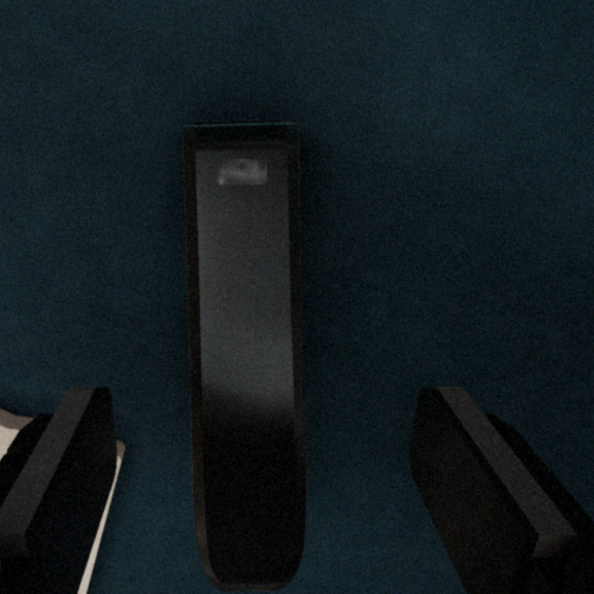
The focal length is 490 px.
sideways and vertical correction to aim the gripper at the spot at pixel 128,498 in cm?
left: 4.7 cm / down: 8.4 cm
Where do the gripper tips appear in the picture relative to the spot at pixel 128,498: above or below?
above
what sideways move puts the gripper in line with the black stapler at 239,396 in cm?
left: 0.5 cm
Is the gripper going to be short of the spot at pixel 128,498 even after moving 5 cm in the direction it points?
yes
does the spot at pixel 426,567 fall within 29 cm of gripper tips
yes
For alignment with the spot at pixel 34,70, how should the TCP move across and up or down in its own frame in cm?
left: 6.0 cm / up: 6.8 cm
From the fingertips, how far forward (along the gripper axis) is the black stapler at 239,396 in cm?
1.5 cm
